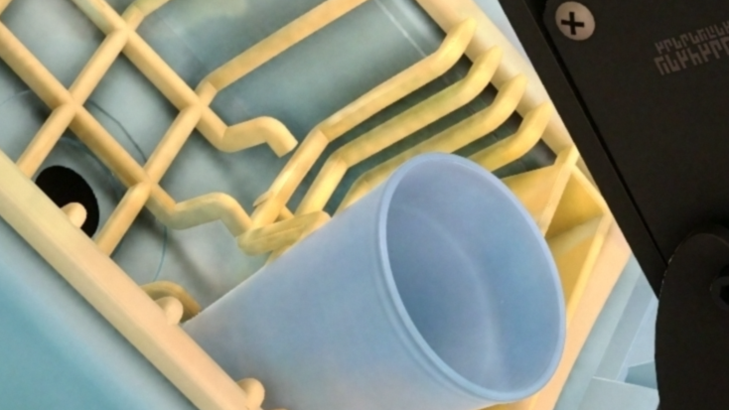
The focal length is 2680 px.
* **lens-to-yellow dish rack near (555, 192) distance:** 58 cm
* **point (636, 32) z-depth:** 24 cm
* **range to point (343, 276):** 49 cm
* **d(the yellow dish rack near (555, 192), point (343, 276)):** 10 cm
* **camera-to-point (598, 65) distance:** 24 cm
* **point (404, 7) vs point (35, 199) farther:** Point (404, 7)
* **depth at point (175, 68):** 60 cm
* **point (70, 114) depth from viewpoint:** 56 cm
